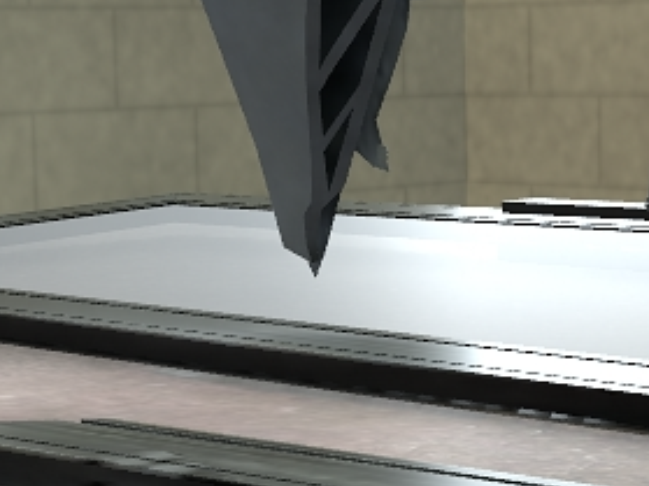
the spot at (573, 417) observed depth (cm):
62
the spot at (296, 203) distance to camera (cm):
24
deeper object, the spot at (345, 40) vs the spot at (359, 368):
spot at (359, 368)
distance camera to the spot at (205, 342) (cm):
74
the spot at (326, 80) depth (cm):
23
range the spot at (573, 417) to the spot at (205, 342) (cm):
17
the spot at (336, 145) z distance from camera (cm):
24
